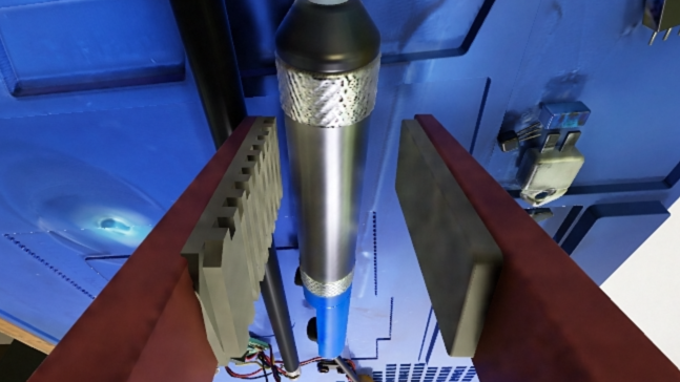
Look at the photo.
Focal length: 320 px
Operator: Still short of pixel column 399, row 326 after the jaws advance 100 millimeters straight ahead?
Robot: No
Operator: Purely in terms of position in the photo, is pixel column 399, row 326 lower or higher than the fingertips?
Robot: Lower
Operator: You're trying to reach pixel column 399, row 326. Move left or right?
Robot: Right
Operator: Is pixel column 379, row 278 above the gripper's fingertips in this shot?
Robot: No
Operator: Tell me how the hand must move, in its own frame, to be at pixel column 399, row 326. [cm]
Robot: Right 3.8 centimeters, then down 13.5 centimeters, then forward 5.2 centimeters
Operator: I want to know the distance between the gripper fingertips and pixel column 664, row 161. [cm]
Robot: 9.9 centimeters
